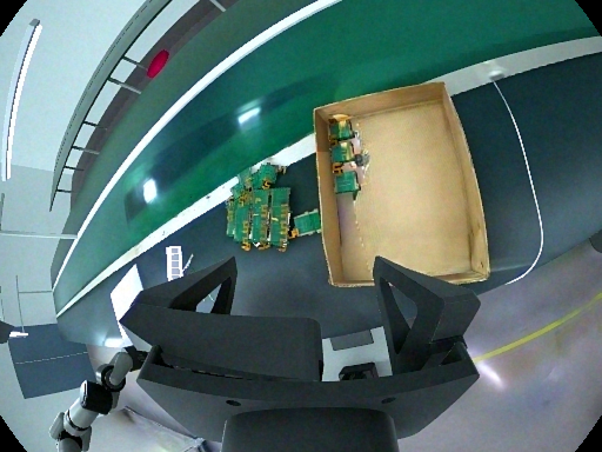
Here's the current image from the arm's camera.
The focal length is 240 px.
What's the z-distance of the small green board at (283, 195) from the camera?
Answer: Approximately 0.553m
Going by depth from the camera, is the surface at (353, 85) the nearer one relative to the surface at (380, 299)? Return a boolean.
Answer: False
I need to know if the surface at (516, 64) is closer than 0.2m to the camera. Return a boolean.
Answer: False
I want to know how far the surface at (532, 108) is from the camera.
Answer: Approximately 0.319m
